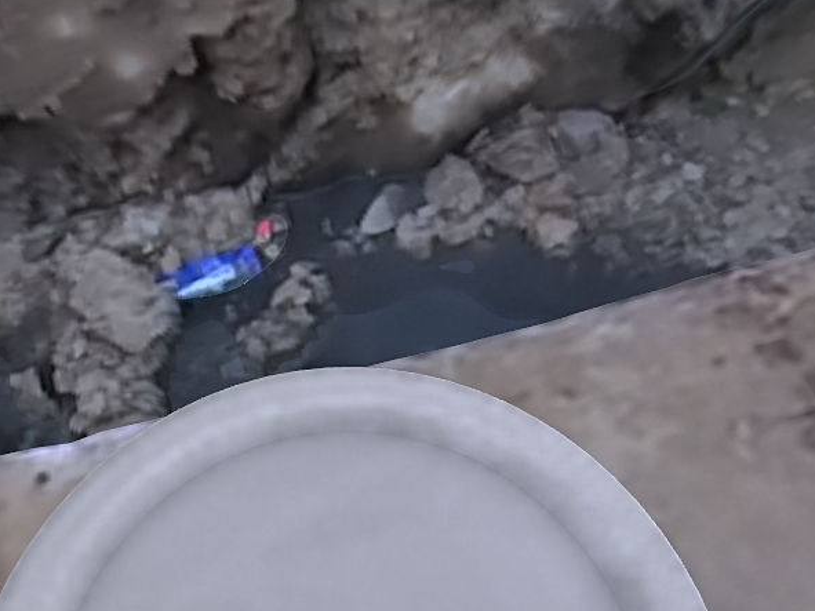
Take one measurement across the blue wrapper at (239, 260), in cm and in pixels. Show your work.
Physical span ~ 10.1 cm
Edge pixels: (186, 297), (287, 228)
Span in pixels = sqrt((287 - 186)**2 + (297 - 228)**2) = 122 px
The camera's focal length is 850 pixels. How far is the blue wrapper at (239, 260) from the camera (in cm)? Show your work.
Distance = focal length * physical span / span in pixels = 850 * 10.1 / 122 = 70.4 cm
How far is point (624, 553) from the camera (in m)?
0.098
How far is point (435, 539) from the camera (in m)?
0.101
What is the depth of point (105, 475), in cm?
10.3
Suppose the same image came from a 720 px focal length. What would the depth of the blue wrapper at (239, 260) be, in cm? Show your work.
Distance = focal length * physical span / span in pixels = 720 * 10.1 / 122 = 59.6 cm
